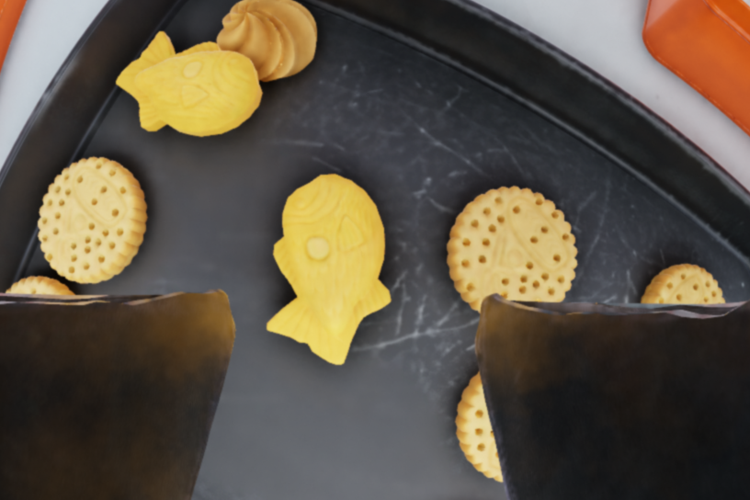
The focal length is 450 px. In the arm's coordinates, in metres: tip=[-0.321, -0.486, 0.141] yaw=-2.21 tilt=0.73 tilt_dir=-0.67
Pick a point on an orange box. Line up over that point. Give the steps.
Orange box: pixel (720, 32)
Going straight down, the gripper lands at: (352, 301)
Error right in the image ≈ 0.157 m
Error up in the image ≈ 0.111 m
Image right, in the arm's axes = (cos(yaw), sin(yaw)) = (cos(-2.21), sin(-2.21)) = (-0.597, -0.803)
Image up, in the arm's axes = (-sin(yaw), cos(yaw)) = (0.803, -0.597)
Move = error right × image right + error up × image up = 0.157 × (-0.597, -0.803) + 0.111 × (0.803, -0.597) = (-0.005, -0.192) m
Goal = tip + move = (-0.321, -0.486) + (-0.005, -0.192) = (-0.326, -0.678) m
Length of the move = √((-0.005)² + (-0.192)²) = 0.192 m
Lined up already (within 0.02 m)? 0.192 ≥ 0.02, so no
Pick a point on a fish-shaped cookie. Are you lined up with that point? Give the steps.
Fish-shaped cookie: pixel (346, 260)
Going straight down, the gripper lands at: (352, 301)
Error right in the image ≈ -0.002 m
Error up in the image ≈ 0.012 m
Image right, in the arm's axes = (cos(yaw), sin(yaw)) = (cos(-2.21), sin(-2.21)) = (-0.597, -0.803)
Image up, in the arm's axes = (-sin(yaw), cos(yaw)) = (0.803, -0.597)
Move = error right × image right + error up × image up = -0.002 × (-0.597, -0.803) + 0.012 × (0.803, -0.597) = (0.011, -0.006) m
Goal = tip + move = (-0.321, -0.486) + (0.011, -0.006) = (-0.310, -0.492) m
Length of the move = √(0.011² + (-0.006)²) = 0.013 m
Lined up (within 0.02 m)? 0.013 < 0.02, so yes
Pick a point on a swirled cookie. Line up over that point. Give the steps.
Swirled cookie: pixel (267, 35)
Going straight down, the gripper lands at: (352, 301)
Error right in the image ≈ -0.034 m
Error up in the image ≈ 0.099 m
Image right, in the arm's axes = (cos(yaw), sin(yaw)) = (cos(-2.21), sin(-2.21)) = (-0.597, -0.803)
Image up, in the arm's axes = (-sin(yaw), cos(yaw)) = (0.803, -0.597)
Move = error right × image right + error up × image up = -0.034 × (-0.597, -0.803) + 0.099 × (0.803, -0.597) = (0.100, -0.032) m
Goal = tip + move = (-0.321, -0.486) + (0.100, -0.032) = (-0.221, -0.518) m
Length of the move = √(0.100² + (-0.032)²) = 0.105 m
Lined up already (within 0.02 m)? 0.105 ≥ 0.02, so no
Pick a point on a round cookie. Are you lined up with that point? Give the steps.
Round cookie: pixel (528, 252)
Going straight down, the gripper lands at: (352, 301)
Error right in the image ≈ 0.061 m
Error up in the image ≈ 0.017 m
Image right, in the arm's axes = (cos(yaw), sin(yaw)) = (cos(-2.21), sin(-2.21)) = (-0.597, -0.803)
Image up, in the arm's axes = (-sin(yaw), cos(yaw)) = (0.803, -0.597)
Move = error right × image right + error up × image up = 0.061 × (-0.597, -0.803) + 0.017 × (0.803, -0.597) = (-0.023, -0.059) m
Goal = tip + move = (-0.321, -0.486) + (-0.023, -0.059) = (-0.344, -0.545) m
Length of the move = √((-0.023)² + (-0.059)²) = 0.063 m
Lined up (within 0.02 m)? 0.063 ≥ 0.02, so no
